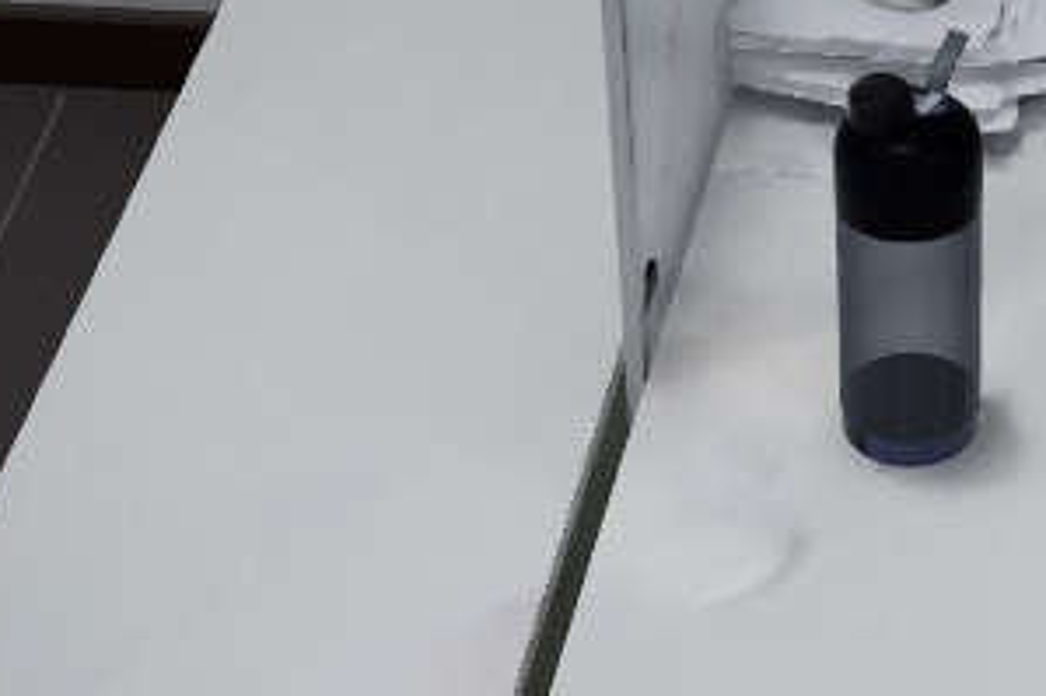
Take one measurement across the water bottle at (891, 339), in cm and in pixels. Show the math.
Real size ~ 7.4 cm
Opposite edges: (840, 339), (982, 339)
Size in pixels = 982 - 840 = 142 px
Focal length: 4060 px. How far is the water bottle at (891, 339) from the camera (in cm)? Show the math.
Distance from the camera = focal length * real size / size in pixels = 4060 * 7.4 / 142 = 211.6 cm
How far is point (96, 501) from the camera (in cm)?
214.8
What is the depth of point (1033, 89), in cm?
237.7
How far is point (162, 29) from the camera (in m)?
3.606
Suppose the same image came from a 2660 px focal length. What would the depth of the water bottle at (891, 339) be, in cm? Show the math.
Distance from the camera = focal length * real size / size in pixels = 2660 * 7.4 / 142 = 138.6 cm
